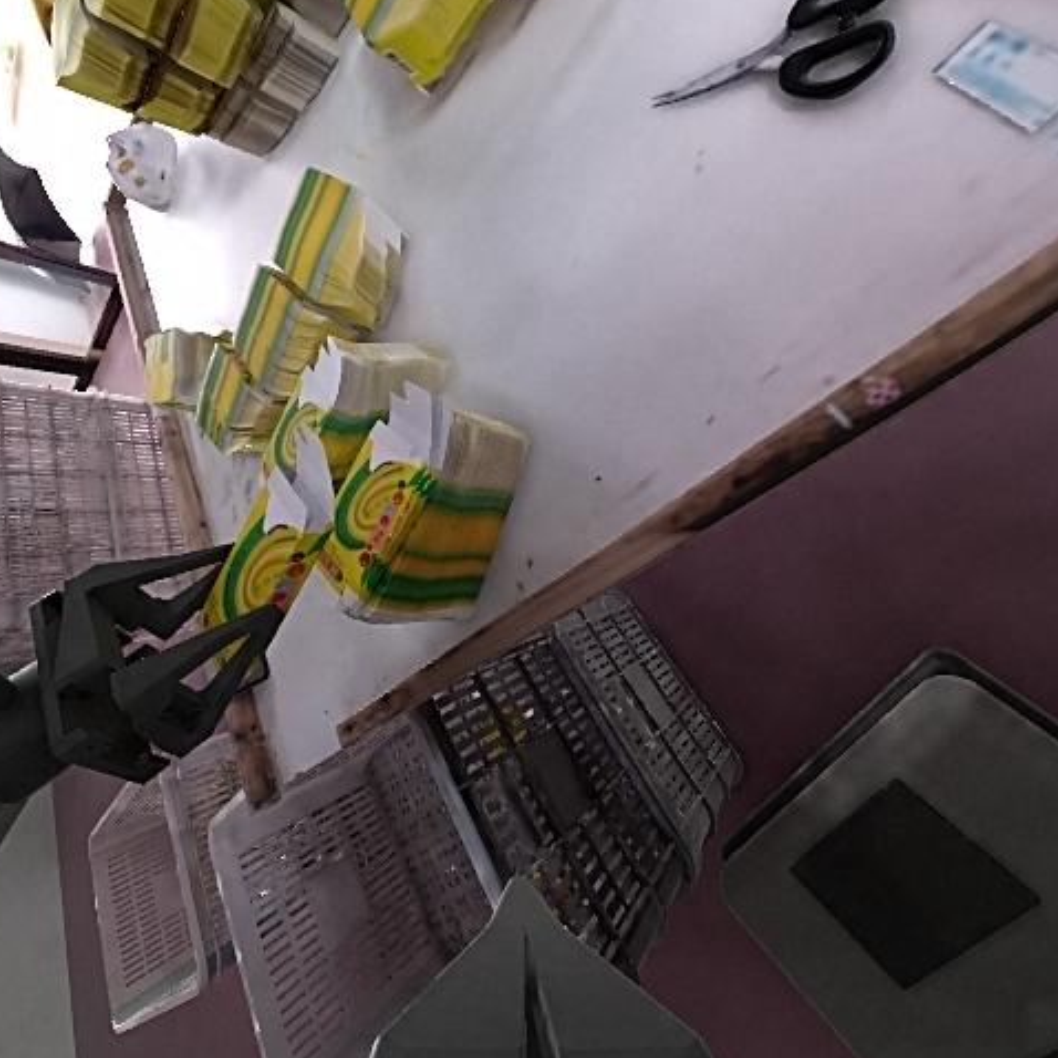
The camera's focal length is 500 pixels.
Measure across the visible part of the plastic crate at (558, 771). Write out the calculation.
Physical span ≈ 67.5 cm
Edge pixels: (245, 996), (639, 777)
Apparent span = √((639 - 245)² + (996 - 777)²) = 451 px
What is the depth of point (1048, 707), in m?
0.669
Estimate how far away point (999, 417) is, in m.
0.703
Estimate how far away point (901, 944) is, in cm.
59.6
